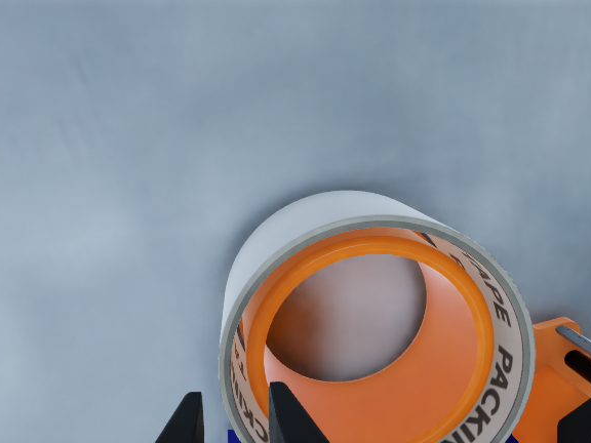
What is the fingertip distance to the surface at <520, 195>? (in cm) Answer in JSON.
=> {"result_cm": 12.9}
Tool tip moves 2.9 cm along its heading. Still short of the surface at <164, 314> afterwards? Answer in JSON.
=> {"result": true}
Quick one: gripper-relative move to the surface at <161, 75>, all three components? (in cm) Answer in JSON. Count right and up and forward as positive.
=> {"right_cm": -2.2, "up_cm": 5.6, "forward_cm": 8.8}
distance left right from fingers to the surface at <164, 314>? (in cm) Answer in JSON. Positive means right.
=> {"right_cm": -2.4}
